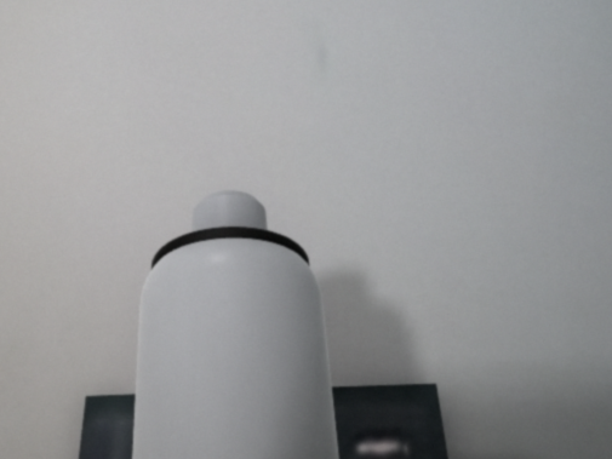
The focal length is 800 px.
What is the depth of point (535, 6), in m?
0.339
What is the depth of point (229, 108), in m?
0.303
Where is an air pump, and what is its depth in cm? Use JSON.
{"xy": [252, 366], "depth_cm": 13.3}
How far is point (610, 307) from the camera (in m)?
0.254
